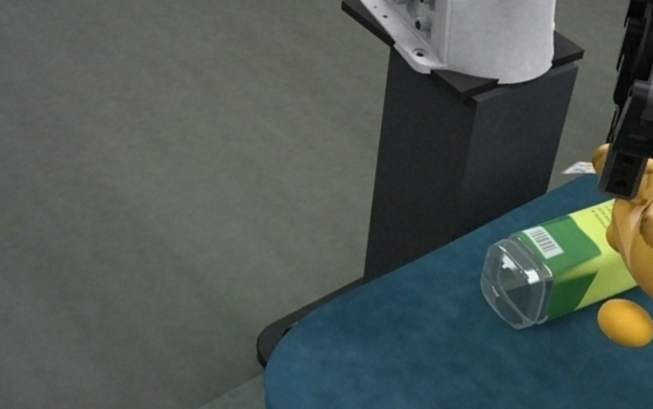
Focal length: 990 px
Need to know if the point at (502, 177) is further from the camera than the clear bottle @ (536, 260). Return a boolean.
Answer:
true
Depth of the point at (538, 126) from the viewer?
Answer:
approx. 103.9 centimetres
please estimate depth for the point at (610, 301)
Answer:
approx. 54.3 centimetres
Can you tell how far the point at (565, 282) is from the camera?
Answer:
approx. 70.2 centimetres
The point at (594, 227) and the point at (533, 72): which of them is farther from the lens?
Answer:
the point at (533, 72)
